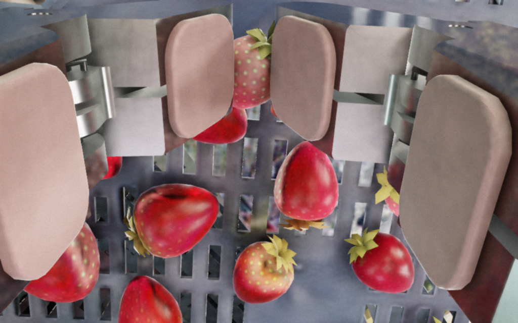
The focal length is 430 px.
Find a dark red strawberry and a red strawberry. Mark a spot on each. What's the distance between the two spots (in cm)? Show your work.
Dark red strawberry: pixel (371, 251), depth ≈ 19.8 cm
Red strawberry: pixel (295, 177), depth ≈ 18.3 cm
Offset in the image plane ≈ 5.0 cm
Depth offset = 19.8 - 18.3 = 1.5 cm
Distance = √(offset in the image plane² + depth offset²) = √(5.0² + 1.5²) = 5.2 cm
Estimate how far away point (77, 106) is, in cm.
9.1
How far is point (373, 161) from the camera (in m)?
0.107
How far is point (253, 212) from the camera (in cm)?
21.6
